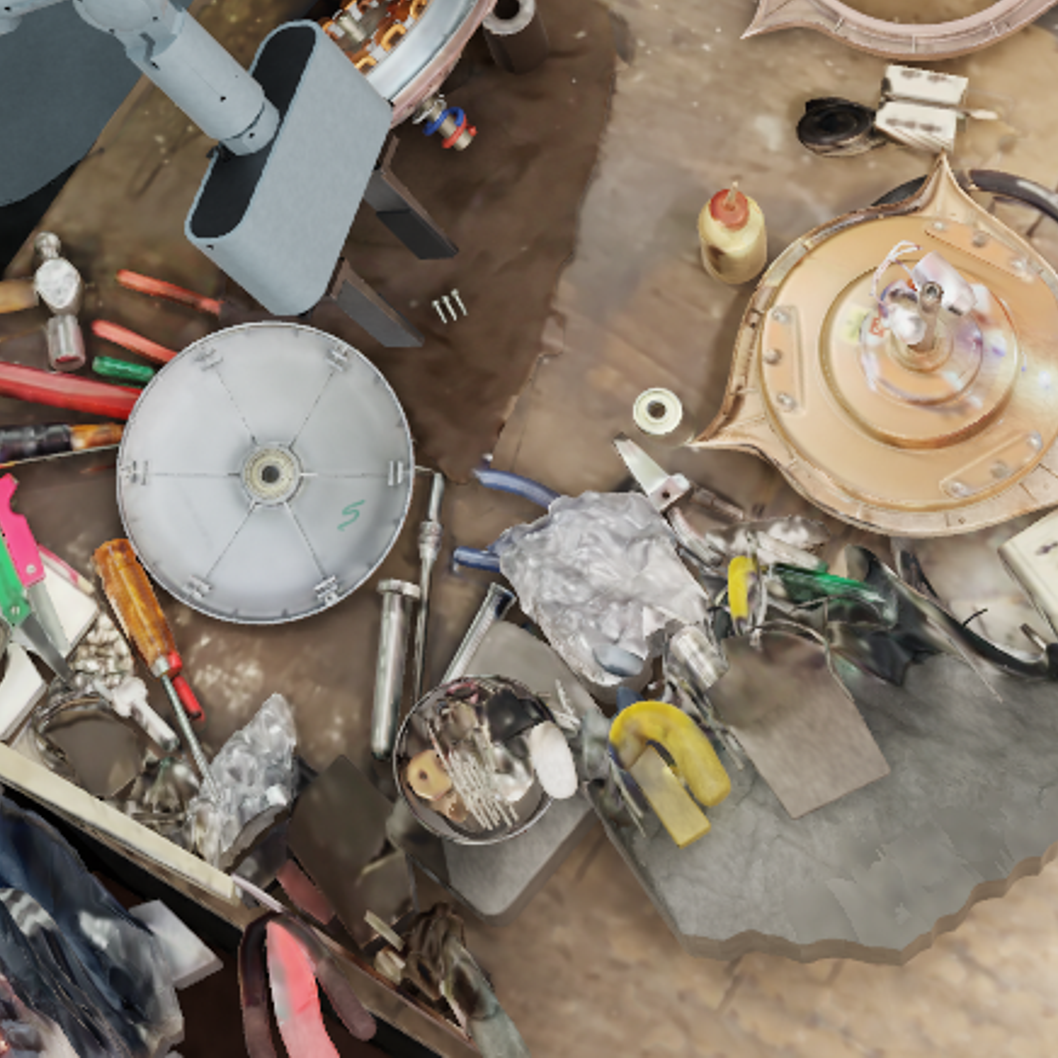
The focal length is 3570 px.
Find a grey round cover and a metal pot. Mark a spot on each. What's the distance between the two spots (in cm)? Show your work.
Grey round cover: pixel (256, 484), depth ≈ 240.5 cm
Metal pot: pixel (515, 717), depth ≈ 222.3 cm
Offset in the image plane ≈ 22.8 cm
Depth offset = 240.5 - 222.3 = 18.2 cm
Total distance = sqrt(offset in the image plane^2 + depth offset^2) = sqrt(22.8^2 + 18.2^2) = 29.2 cm
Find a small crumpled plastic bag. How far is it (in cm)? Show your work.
Location: (260, 789)
Opposite edges: (194, 836), (295, 735)
Size in the image = sqrt((295 - 194)^2 + (836 - 735)^2) = 143 px
True size ≈ 9.1 cm
Depth = focal length * true size / size in the image = 3570 * 9.1 / 143 = 227.2 cm
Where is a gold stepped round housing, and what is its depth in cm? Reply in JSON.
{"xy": [903, 314], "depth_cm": 231.9}
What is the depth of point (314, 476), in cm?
240.8
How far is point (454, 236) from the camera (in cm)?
248.5
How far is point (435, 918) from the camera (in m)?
2.264
